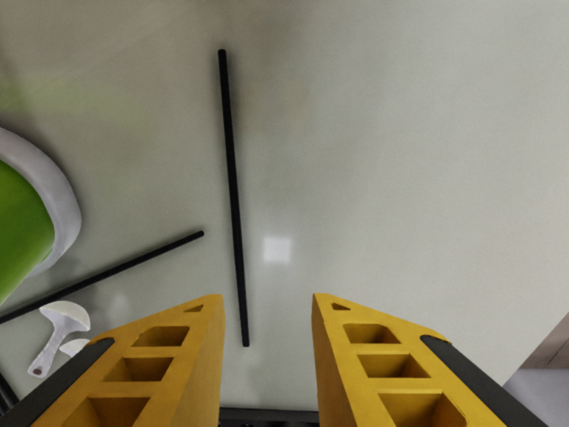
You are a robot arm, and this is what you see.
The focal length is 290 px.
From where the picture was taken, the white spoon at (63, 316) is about 23.8 cm away.
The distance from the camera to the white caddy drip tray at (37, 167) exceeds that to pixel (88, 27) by 2.1 cm.
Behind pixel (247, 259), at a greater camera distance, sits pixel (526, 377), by 116.5 cm.
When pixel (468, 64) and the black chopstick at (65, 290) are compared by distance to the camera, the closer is pixel (468, 64).
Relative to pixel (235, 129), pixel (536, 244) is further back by 5.2 cm.
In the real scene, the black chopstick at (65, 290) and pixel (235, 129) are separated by 19.5 cm, point to point.
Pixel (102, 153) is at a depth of 17.0 cm.
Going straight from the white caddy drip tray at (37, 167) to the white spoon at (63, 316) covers 15.2 cm.
